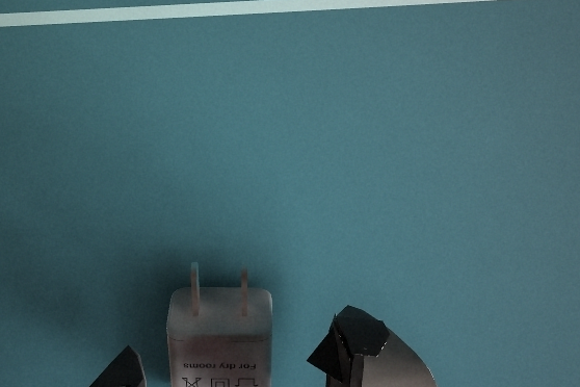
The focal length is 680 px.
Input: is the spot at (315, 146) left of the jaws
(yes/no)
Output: No
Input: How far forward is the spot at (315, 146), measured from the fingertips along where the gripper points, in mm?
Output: 5 millimeters
